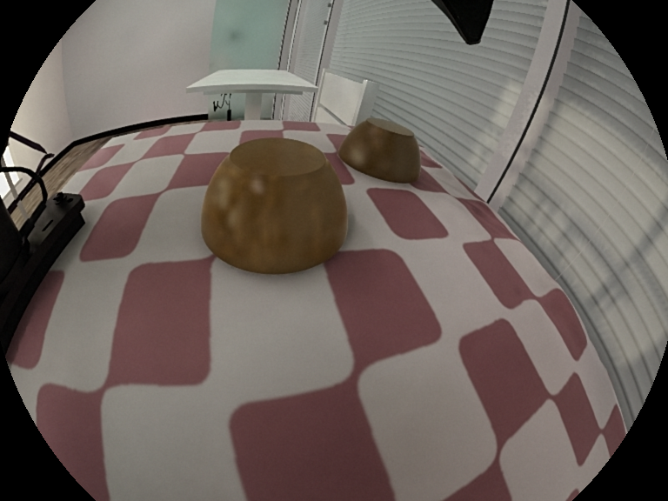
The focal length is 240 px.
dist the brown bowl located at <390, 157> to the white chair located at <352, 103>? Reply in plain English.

Around 357 millimetres.

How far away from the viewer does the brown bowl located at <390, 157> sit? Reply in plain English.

It's roughly 257 millimetres from the lens.

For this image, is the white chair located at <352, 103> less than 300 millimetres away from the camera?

No.

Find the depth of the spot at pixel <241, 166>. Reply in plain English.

128 millimetres from the camera.

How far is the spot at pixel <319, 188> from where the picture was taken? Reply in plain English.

The spot at pixel <319, 188> sits about 140 millimetres away.

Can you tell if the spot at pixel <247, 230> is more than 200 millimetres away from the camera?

No.

